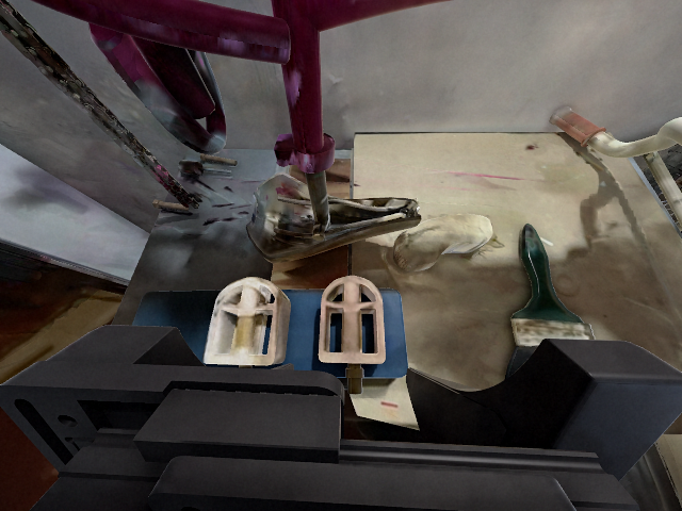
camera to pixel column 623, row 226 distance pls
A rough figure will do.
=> It's 34cm away.
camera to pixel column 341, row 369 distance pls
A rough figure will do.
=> It's 22cm away.
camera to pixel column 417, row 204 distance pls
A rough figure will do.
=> It's 27cm away.
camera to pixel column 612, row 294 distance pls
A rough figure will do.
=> It's 31cm away.
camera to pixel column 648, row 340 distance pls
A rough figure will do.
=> It's 28cm away.
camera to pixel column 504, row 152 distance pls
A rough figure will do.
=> It's 41cm away.
